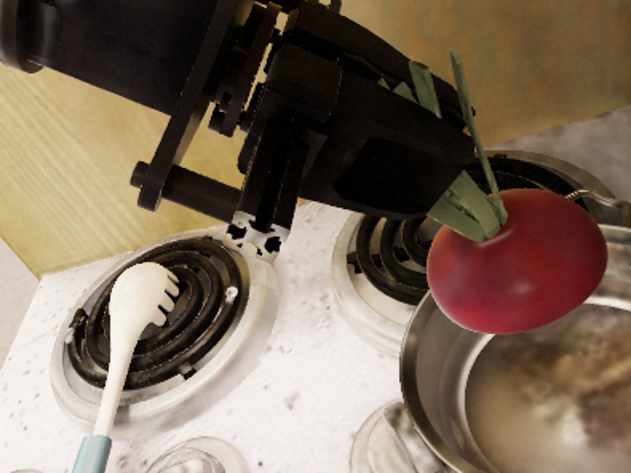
**Find the distance between the surface at (x=45, y=355) and the surface at (x=464, y=85). Answer in cm.**
Approximately 30.4 centimetres.

**Give me the range from the camera to the radish near (x=497, y=270). Answer in cm.**
Approximately 16.4 centimetres.

**How far does the camera sit from the surface at (x=27, y=61) (cm)?**
Approximately 13.3 centimetres.

**is the camera less than 20 centimetres away from the surface at (x=250, y=133)**
Yes.

**Check if the surface at (x=368, y=269) is closer to camera than the surface at (x=411, y=398).**
No.

**How far is the surface at (x=515, y=438) from me, looking through this camera (cm)?**
Approximately 21.5 centimetres.

**Which is nearest the camera out of the surface at (x=464, y=85) and the surface at (x=45, y=355)?**
The surface at (x=464, y=85).

